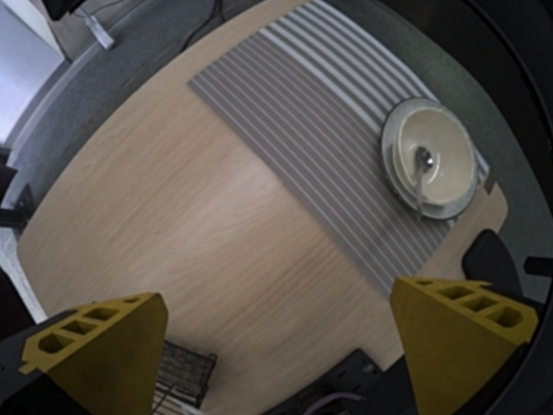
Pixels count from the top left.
[INFO] the silver metal spoon near 423,153 depth from viewpoint (centimeters): 30.2
[INFO] the spot at 184,182 distance from viewpoint (centimeters): 32.2
[INFO] the black wire basket near 158,389 camera depth (centimeters): 17.9
[INFO] the round ceramic container near 459,176 depth (centimeters): 27.1
[INFO] straight-line distance the silver metal spoon near 423,153 to the black wire basket near 158,389 (centimeters): 42.5
[INFO] the spot at 288,54 depth from viewpoint (centimeters): 33.7
[INFO] nearer item, the spot at 494,40 vs the spot at 181,267: spot at 181,267
